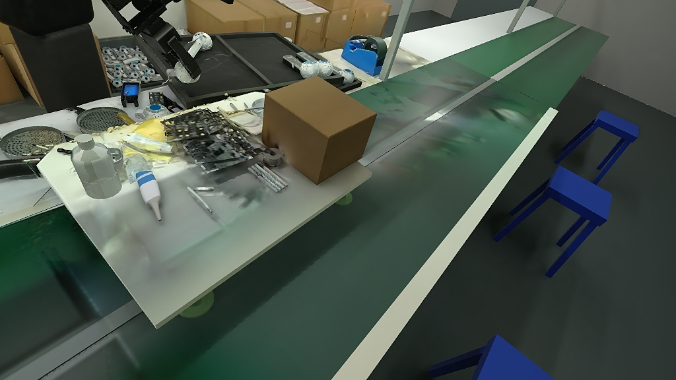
What is the true 3D distance from the point at (x=168, y=289) to the white handheld gadget at (x=293, y=63)? 912mm
Compare the depth of the point at (x=76, y=188) and the circuit board panel at (x=187, y=131). Which is farther? the circuit board panel at (x=187, y=131)
Give the depth of the cardboard carton at (x=334, y=126) relative to the camera. 690mm
Is the blue tape dispenser at (x=364, y=62) nearer to the point the photo was taken from than the white handheld gadget at (x=293, y=63)? no
From the camera's point of view, is the point at (x=168, y=289) or the point at (x=454, y=369) farther away? the point at (x=454, y=369)
When you look at this picture and think about how far things are from the camera, which would you say is nearer, the point at (x=57, y=306) or the point at (x=52, y=214)? the point at (x=57, y=306)
Taking 900mm as the threshold, is the point at (x=14, y=119) beyond it from the camera? yes
How far back from the lens is the point at (x=362, y=202)? 875mm
